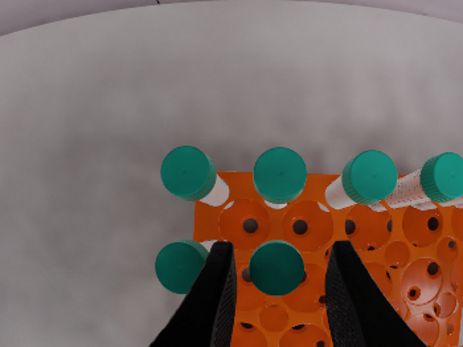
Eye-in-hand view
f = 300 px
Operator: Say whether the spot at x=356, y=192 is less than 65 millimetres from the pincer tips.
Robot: yes
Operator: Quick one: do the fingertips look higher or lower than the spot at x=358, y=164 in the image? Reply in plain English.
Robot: In the image, the fingertips appear lower than the spot at x=358, y=164.
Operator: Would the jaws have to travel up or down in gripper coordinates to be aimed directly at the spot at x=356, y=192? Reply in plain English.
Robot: Move the gripper up.
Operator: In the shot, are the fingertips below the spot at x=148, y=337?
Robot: No.
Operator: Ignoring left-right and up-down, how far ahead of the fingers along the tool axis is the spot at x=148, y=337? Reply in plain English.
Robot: 33 millimetres.
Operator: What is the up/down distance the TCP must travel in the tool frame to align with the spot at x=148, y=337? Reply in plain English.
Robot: About 148 millimetres down.
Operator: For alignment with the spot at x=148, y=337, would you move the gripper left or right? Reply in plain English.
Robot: I'm going with left.
